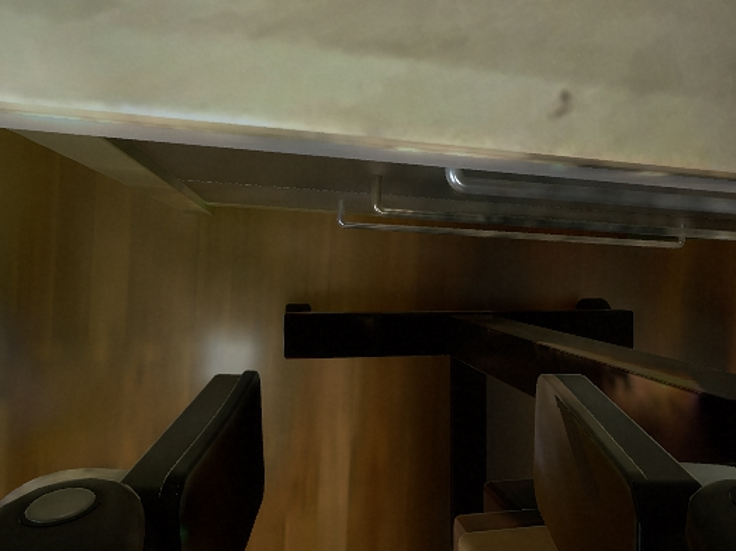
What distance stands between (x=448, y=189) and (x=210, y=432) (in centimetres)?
48.6

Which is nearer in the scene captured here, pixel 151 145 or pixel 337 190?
pixel 151 145

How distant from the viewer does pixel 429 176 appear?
0.459 m

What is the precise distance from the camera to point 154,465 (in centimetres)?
6.0

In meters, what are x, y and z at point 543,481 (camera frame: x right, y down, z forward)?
(0.026, 0.031, 0.087)

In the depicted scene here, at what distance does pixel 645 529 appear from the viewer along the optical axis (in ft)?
0.176

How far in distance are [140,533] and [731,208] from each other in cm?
33.4

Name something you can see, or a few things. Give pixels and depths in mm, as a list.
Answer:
- drawer [507, 187]: 276 mm

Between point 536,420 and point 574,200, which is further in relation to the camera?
point 574,200

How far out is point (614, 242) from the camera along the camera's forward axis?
762mm

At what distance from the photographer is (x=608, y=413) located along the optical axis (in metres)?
0.072

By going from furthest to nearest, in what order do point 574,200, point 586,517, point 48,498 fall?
point 574,200, point 586,517, point 48,498

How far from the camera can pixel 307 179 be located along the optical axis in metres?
0.516

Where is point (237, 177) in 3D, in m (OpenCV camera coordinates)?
(-0.120, -0.091, 0.533)

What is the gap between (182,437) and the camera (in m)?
0.067

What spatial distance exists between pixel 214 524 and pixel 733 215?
28.50 inches

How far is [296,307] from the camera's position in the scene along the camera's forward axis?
999mm

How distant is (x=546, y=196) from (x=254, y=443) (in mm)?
231
